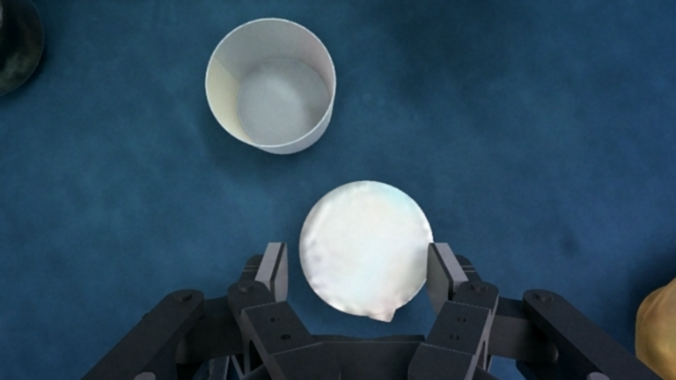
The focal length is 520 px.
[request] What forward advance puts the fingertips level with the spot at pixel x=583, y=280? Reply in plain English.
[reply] Roughly 42 millimeters.
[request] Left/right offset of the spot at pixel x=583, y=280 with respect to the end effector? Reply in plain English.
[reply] Roughly 112 millimeters right.
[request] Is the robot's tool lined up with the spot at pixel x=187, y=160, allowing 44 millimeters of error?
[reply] no
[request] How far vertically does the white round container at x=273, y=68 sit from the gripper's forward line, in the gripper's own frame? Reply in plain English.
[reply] Go 73 millimeters up.
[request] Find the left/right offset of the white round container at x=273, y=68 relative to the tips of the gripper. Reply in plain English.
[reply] Looks like 40 millimeters left.
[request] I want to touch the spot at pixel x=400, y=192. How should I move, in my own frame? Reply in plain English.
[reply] 18 millimeters right, 27 millimeters up and 14 millimeters forward.
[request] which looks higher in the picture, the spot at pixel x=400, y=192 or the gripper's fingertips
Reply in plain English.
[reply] The spot at pixel x=400, y=192 is higher in the picture.
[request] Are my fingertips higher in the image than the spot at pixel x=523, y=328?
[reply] Yes.
